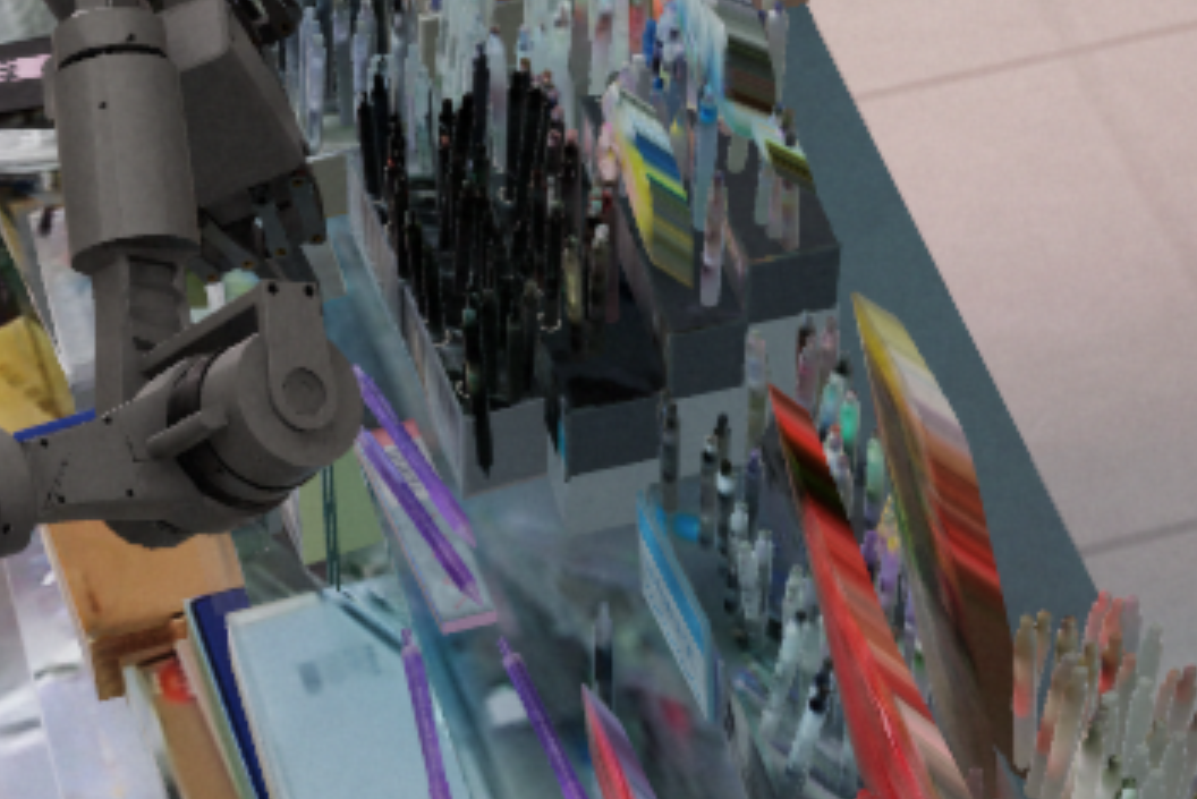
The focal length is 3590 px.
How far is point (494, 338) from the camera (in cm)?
194.8
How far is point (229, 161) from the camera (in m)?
1.759
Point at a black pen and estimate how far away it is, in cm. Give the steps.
Position in the image: (447, 205)
Edge pixels: (371, 58), (545, 475)
Size in the image = √((545 − 371)² + (475 − 58)²) = 452 px
Real size ≈ 25.6 cm
Depth = focal length × real size / size in the image = 3590 × 25.6 / 452 = 203.3 cm
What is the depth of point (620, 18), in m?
2.000
